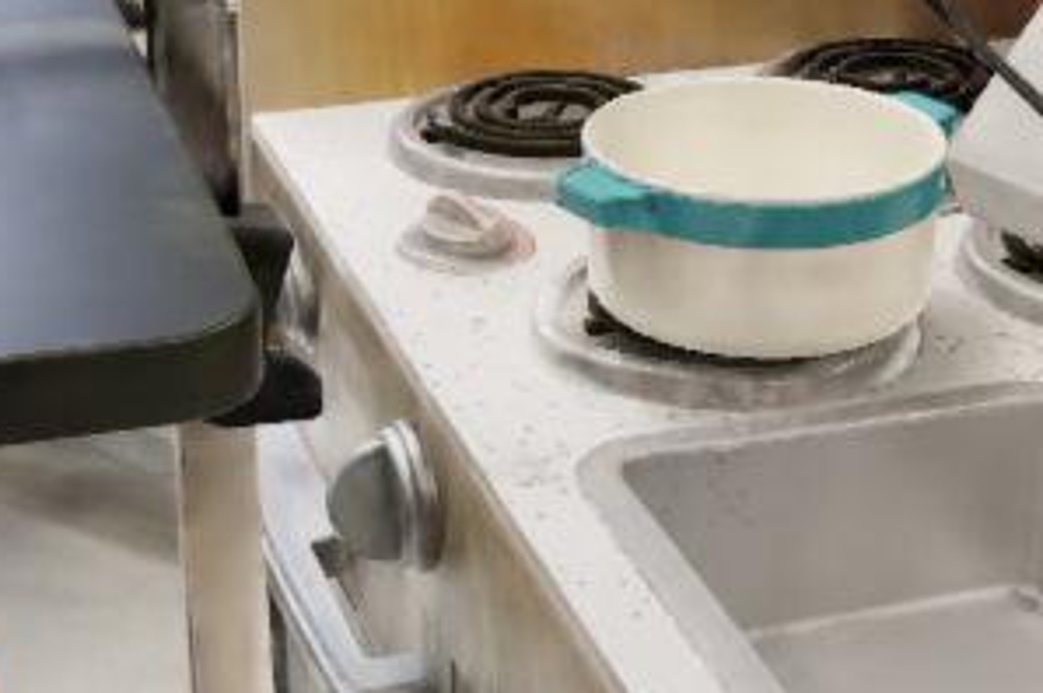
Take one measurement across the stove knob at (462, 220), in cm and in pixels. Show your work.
Real span ≈ 3.4 cm
Edge pixels: (420, 220), (507, 220)
Span in the image = 507 - 420 = 87 px
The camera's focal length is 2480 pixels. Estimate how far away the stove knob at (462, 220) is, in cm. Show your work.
Depth = focal length × real span / span in the image = 2480 × 3.4 / 87 = 96.9 cm
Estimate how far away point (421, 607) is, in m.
0.910
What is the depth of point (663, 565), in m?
0.722
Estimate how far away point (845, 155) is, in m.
0.898
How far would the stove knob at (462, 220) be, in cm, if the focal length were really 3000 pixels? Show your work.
Depth = focal length × real span / span in the image = 3000 × 3.4 / 87 = 117.2 cm
